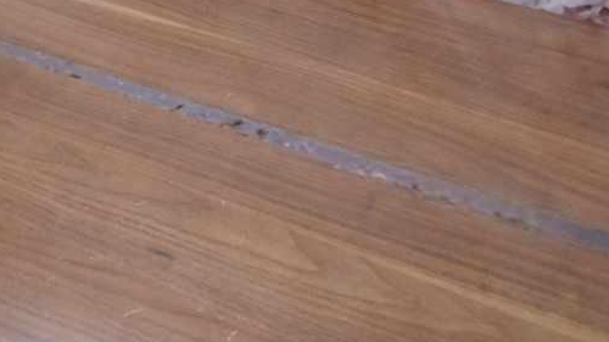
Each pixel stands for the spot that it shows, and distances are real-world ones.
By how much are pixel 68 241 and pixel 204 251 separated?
105mm

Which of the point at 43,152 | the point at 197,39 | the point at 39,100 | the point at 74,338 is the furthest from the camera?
the point at 197,39

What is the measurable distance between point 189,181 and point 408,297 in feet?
0.640

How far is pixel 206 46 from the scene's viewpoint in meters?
0.457

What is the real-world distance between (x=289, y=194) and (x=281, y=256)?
0.055 m

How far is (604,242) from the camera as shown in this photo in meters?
0.347

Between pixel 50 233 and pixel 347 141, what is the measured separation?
0.253 meters

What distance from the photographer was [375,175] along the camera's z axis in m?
0.375

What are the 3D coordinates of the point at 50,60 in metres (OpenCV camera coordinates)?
(-0.255, -0.111, 0.441)

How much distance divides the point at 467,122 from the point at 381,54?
0.111 meters

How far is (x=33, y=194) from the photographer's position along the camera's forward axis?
0.356 m

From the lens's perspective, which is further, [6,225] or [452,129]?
[452,129]

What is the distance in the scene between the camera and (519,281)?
0.327m

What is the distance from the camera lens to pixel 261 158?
38.2cm

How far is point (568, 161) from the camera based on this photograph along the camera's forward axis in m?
0.388

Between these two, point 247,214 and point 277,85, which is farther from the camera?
point 277,85

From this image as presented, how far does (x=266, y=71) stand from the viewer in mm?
440

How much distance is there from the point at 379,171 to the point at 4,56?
15.35 inches

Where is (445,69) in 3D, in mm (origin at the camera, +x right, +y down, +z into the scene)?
(138, -99, 446)

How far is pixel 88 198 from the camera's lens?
13.99 inches

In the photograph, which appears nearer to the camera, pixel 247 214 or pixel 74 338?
pixel 74 338

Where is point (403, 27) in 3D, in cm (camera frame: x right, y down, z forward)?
(10.5, -15.2, 48.0)

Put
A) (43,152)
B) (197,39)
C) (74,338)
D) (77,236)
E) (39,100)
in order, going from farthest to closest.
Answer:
(197,39)
(39,100)
(43,152)
(77,236)
(74,338)
